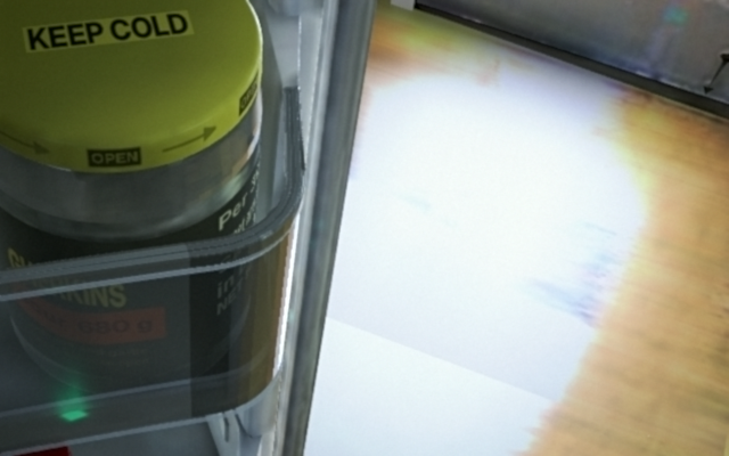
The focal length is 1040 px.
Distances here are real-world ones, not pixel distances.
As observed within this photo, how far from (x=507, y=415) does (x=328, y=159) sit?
1.69 metres

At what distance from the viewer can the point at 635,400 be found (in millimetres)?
2138

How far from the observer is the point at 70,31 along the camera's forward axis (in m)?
0.28

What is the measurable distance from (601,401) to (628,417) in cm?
6.0

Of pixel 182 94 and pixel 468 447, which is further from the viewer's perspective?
pixel 468 447

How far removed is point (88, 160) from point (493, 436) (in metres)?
1.87

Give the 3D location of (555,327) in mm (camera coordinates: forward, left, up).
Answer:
(2229, -407, -213)

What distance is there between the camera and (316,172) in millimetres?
468

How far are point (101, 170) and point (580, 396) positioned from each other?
196.7 cm

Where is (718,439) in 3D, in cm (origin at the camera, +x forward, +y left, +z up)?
(210.3, -71.2, -42.5)

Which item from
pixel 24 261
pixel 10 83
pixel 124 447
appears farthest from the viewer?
pixel 124 447

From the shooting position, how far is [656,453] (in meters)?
2.07

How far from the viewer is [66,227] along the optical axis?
27.9 cm

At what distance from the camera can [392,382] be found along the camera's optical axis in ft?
6.88

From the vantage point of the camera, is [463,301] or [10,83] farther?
[463,301]

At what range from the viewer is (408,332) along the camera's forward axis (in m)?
2.18

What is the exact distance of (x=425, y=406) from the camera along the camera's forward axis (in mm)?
2073

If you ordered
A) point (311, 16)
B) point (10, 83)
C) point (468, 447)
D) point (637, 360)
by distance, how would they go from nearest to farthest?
point (10, 83)
point (311, 16)
point (468, 447)
point (637, 360)

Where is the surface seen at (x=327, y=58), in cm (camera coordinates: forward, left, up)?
(41.1, 1.5, 6.7)

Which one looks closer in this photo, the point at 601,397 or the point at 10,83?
the point at 10,83

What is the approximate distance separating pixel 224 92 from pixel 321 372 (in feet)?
6.08

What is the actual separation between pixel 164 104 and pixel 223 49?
2.6 centimetres

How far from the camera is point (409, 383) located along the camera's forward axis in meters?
2.10
